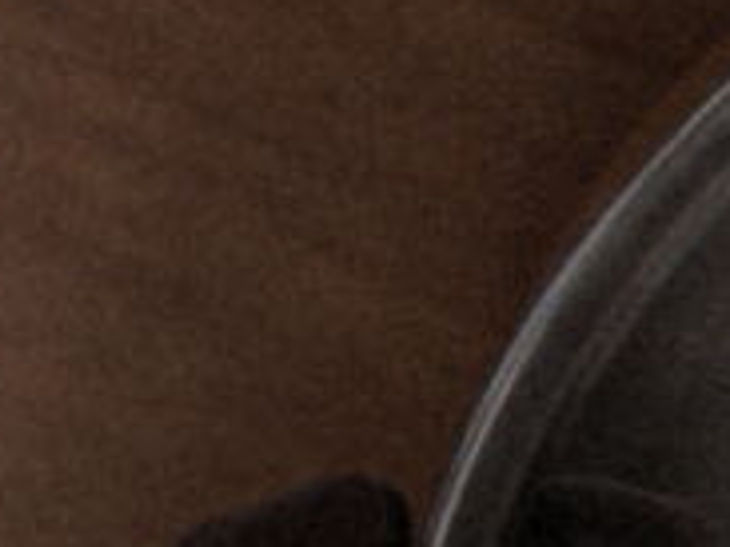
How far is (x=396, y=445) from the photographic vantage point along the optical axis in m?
0.131

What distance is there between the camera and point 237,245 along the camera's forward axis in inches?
5.03

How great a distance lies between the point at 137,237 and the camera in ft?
0.420

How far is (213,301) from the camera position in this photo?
0.423 feet

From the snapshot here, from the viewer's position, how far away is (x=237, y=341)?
0.130 metres

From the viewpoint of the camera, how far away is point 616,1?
0.399ft

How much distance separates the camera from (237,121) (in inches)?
4.93

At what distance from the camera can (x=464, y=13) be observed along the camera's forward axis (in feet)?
0.402
